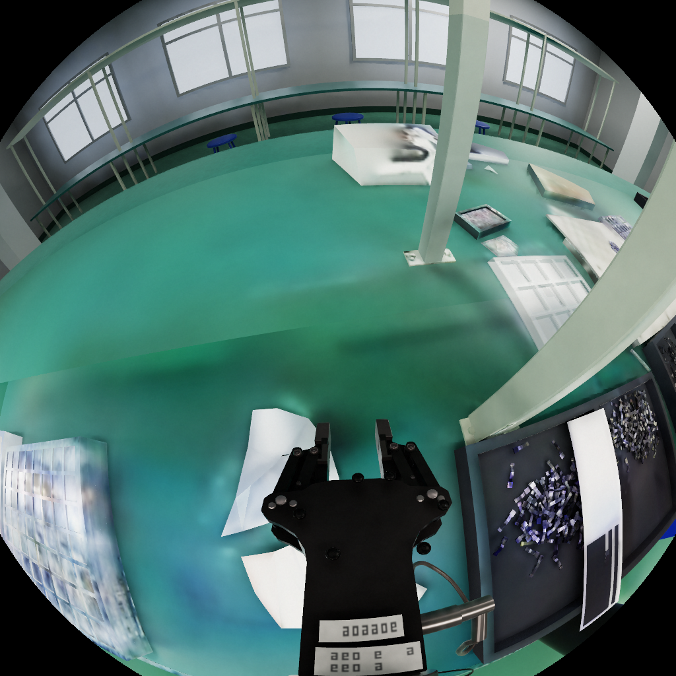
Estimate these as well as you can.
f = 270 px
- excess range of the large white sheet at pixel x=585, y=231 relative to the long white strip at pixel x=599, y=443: 26.0 centimeters
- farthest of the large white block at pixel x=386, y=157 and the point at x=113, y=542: The large white block at pixel x=386, y=157
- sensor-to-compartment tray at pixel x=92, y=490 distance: 23.0 centimeters
